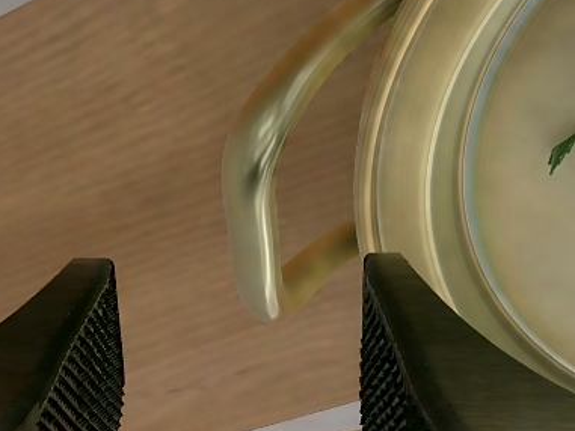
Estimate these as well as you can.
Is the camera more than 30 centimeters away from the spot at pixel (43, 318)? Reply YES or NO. NO
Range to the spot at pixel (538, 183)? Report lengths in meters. About 0.194 meters
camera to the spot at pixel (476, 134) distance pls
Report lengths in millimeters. About 194 millimeters
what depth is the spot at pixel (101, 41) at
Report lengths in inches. About 10.4 inches
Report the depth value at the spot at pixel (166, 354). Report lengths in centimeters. About 33.2 centimeters
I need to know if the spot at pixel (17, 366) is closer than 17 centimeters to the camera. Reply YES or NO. YES
